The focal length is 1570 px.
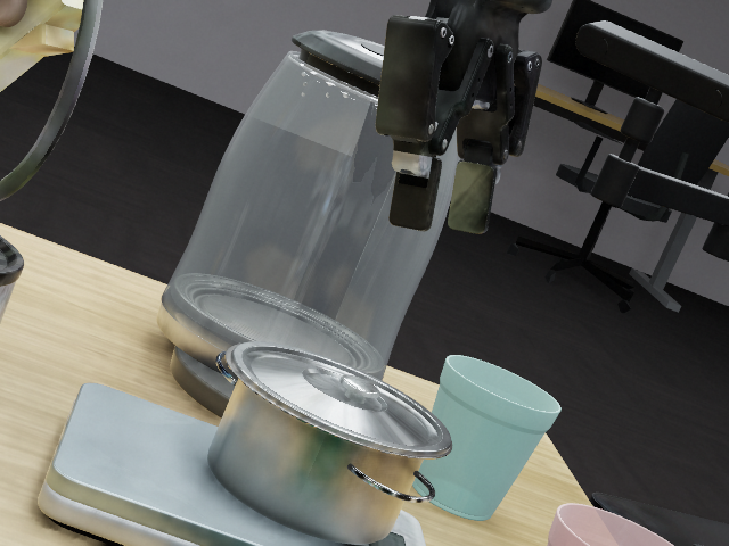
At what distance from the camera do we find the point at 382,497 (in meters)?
0.763

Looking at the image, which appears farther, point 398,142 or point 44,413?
point 44,413

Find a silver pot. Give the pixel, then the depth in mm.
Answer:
(308, 468), 746 mm

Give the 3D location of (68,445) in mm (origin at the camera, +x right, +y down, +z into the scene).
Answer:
(-140, 82, 743)

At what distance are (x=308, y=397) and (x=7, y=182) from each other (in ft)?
1.035

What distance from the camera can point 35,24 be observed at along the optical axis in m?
0.480

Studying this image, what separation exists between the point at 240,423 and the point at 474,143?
0.692 feet

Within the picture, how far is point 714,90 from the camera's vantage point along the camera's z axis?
4.310 feet

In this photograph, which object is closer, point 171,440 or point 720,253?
point 171,440

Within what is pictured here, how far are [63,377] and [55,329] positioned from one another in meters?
0.084

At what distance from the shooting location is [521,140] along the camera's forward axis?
0.872m

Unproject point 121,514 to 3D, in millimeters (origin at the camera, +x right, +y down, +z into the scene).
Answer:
(-110, 110, 711)

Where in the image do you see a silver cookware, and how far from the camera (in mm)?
(410, 432), 781 mm

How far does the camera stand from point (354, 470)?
2.432 ft

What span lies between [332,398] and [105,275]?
428mm

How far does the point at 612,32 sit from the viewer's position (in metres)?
1.376

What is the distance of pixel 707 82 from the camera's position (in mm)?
1317

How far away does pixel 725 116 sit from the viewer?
131.4 centimetres

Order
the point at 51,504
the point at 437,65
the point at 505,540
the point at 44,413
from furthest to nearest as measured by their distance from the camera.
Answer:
the point at 505,540 > the point at 44,413 > the point at 437,65 > the point at 51,504
